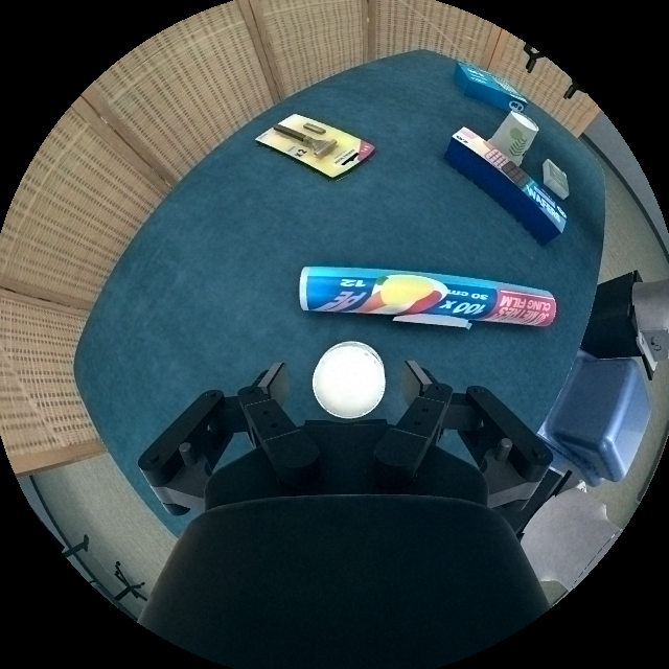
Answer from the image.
[request] please estimate depth for the spot at pixel (391, 406)
I need it in centimeters. A rough figure will do. Answer in a sentence.
[reply] The distance from the camera to the spot at pixel (391, 406) is 25 centimetres.
[request] Please compute the straight-line distance between the white paper cup near (356, 370) and the yellow razor package near (330, 150). I need it in centimeters. A rough figure will do. Answer in a sentence.
[reply] From the white paper cup near (356, 370) to the yellow razor package near (330, 150) it is 32 centimetres.
[request] Please tell me the depth of the white paper cup near (356, 370) as seen from the camera. I need it in centimeters. A rough figure will do. Answer in a sentence.
[reply] Looking through the camera, the white paper cup near (356, 370) is about 17 centimetres away.
[request] Quick one: the yellow razor package near (330, 150) or the spot at pixel (466, 412), which is farther out from the camera? Answer in a sentence.
[reply] Between the spot at pixel (466, 412) and the yellow razor package near (330, 150), the one lying at greater depth is the yellow razor package near (330, 150).
[request] So how far away from us is the spot at pixel (193, 459) in this picture (centimeters)? A rough figure will do. Answer in a sentence.
[reply] From the viewpoint of this photo, the spot at pixel (193, 459) is 7 centimetres away.
[request] Work out how far the spot at pixel (276, 442) is from the camera's viewpoint. I need it in centimeters. A rough figure will do. Answer in a sentence.
[reply] Relative to the camera, the spot at pixel (276, 442) sits at a depth of 6 centimetres.
[request] The spot at pixel (192, 486): more than 3.1 centimetres from the lens or not? Write 1 for yes and 0 for no.
[reply] 1
